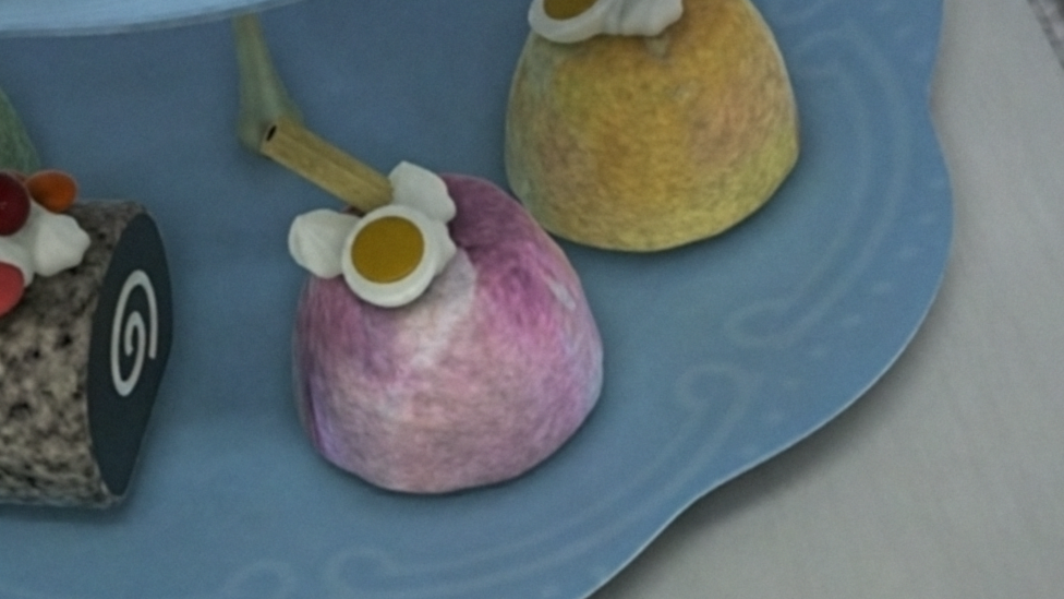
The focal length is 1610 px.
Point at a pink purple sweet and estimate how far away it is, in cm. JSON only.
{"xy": [481, 345], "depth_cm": 25.6}
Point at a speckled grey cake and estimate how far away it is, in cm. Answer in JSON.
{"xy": [70, 402], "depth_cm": 25.2}
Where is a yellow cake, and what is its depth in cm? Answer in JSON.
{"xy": [623, 72], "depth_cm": 27.8}
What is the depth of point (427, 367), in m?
0.256
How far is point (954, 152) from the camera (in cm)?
31.3
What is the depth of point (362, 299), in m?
0.257
